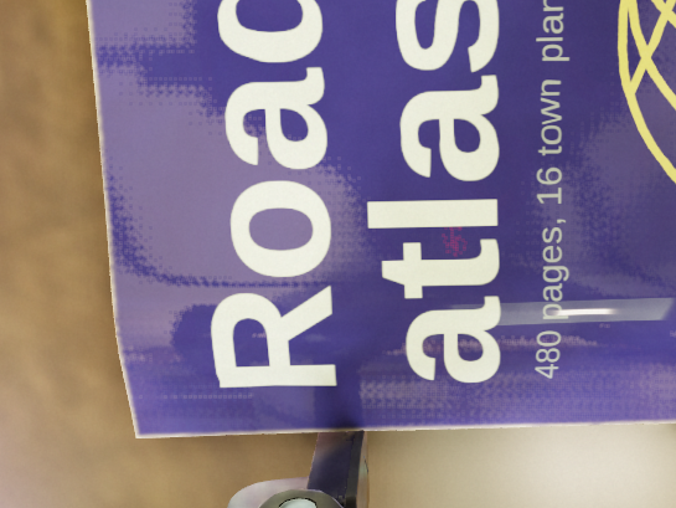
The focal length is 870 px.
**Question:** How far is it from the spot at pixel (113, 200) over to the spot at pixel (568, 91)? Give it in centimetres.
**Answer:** 6.7 cm

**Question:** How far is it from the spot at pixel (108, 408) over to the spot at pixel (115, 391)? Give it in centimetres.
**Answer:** 0.4 cm

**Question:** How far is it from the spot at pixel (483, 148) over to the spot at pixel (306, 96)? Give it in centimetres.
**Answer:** 2.6 cm

